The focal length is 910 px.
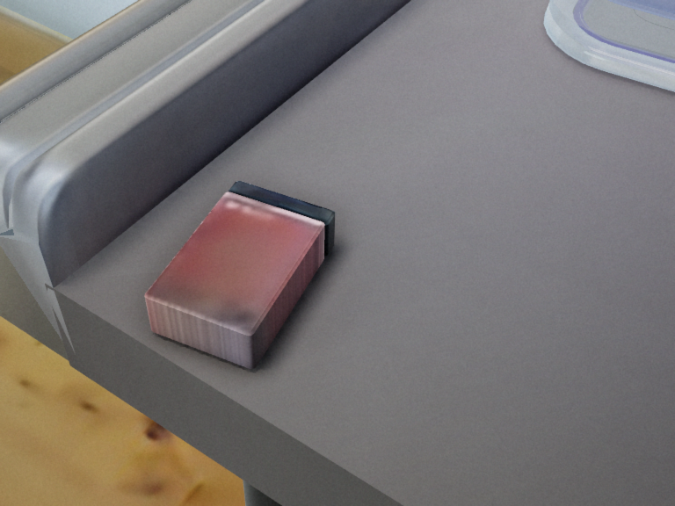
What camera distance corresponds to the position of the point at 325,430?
185 mm

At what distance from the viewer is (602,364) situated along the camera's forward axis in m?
0.198

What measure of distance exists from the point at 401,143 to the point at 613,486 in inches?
4.36

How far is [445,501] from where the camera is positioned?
0.174 m

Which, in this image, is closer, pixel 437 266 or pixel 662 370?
pixel 662 370

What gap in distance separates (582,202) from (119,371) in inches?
4.87

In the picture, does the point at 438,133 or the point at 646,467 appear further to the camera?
the point at 438,133

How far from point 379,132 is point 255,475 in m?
0.101

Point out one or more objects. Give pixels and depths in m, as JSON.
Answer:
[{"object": "small red block", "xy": [242, 282], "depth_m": 0.195}]

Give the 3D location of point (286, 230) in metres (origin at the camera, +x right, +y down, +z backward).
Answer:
(-0.012, -0.005, -0.206)

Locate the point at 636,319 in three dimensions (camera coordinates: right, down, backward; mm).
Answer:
(68, 15, -207)

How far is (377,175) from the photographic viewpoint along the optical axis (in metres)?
0.240

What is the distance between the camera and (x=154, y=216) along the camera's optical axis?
22.7 centimetres

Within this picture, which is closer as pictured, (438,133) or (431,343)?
(431,343)

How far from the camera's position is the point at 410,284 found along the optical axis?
0.699 feet

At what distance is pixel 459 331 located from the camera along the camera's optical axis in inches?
8.01

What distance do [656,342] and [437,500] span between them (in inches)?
2.58

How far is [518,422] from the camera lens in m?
0.187
